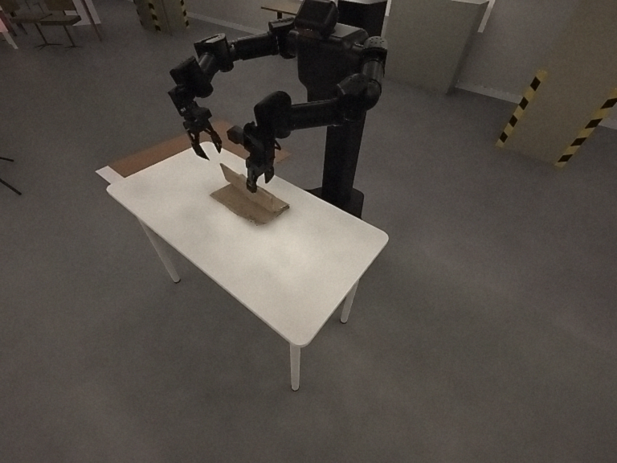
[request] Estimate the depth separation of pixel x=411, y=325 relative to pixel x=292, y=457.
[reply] Around 0.45 meters.
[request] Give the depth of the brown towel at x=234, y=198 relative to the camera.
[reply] Around 1.25 meters.
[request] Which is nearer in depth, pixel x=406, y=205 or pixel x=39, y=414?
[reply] Pixel x=39, y=414.
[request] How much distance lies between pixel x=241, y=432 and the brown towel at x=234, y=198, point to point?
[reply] Around 1.11 meters.
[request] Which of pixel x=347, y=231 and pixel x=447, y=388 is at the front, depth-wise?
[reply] Pixel x=347, y=231.
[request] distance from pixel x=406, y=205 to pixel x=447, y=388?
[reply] Around 1.47 meters.
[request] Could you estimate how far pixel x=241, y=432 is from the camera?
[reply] Around 1.31 meters.
